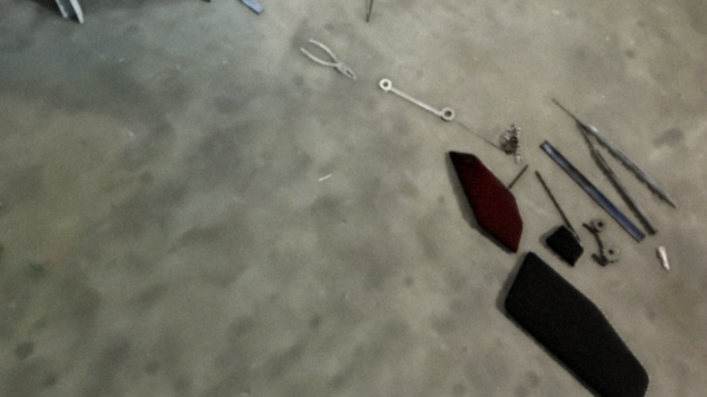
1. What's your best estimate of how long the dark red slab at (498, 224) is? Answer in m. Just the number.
0.27
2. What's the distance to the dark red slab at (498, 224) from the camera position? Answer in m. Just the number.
1.39
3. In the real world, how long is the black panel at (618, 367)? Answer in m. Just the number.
0.38
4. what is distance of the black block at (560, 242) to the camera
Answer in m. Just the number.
1.40
